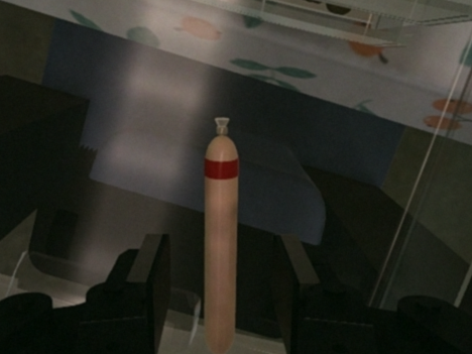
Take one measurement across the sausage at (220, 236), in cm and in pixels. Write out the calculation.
True span ~ 1.1 cm
Opposite edges: (204, 236), (236, 236)
Span in pixels = 236 - 204 = 32 px
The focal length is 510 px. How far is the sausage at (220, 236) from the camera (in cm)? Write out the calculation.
Depth = focal length * true span / span in pixels = 510 * 1.1 / 32 = 17.5 cm
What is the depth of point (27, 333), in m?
0.102
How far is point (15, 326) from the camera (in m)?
0.100
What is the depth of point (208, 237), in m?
0.170
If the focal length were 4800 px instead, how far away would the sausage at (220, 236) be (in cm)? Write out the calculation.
Depth = focal length * true span / span in pixels = 4800 * 1.1 / 32 = 165.0 cm
